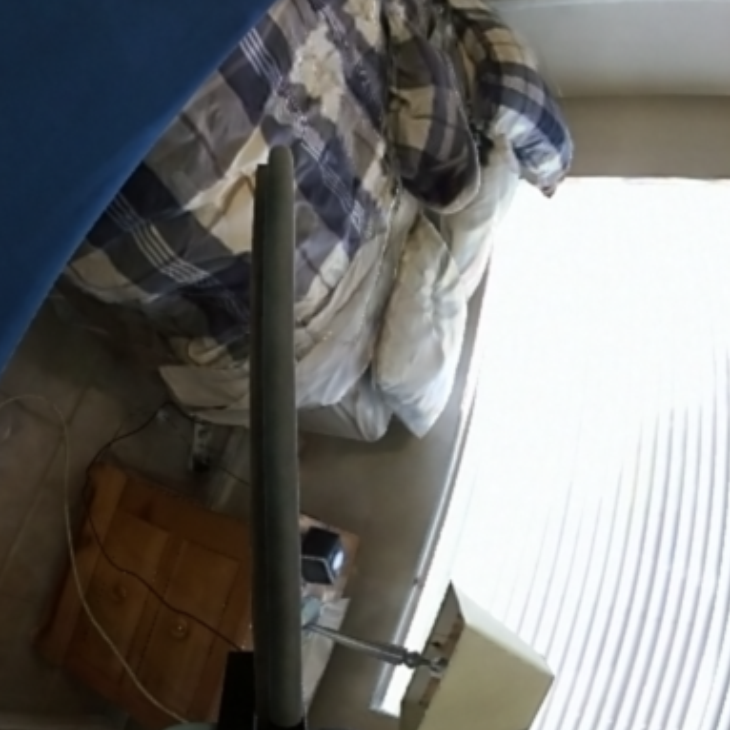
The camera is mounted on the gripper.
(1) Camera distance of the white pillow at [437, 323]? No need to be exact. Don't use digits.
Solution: One hundred fourteen centimetres.
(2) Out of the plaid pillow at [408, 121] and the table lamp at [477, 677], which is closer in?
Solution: The table lamp.
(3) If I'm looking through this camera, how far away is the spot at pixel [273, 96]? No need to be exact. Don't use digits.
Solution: Sixty-nine centimetres.
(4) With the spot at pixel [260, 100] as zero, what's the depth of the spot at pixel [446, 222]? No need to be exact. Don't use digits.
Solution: Sixty-four centimetres.
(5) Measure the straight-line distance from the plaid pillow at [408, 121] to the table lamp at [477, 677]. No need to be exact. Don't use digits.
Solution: One hundred nine centimetres.
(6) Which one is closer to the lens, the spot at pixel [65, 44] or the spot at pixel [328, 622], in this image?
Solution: The spot at pixel [65, 44].
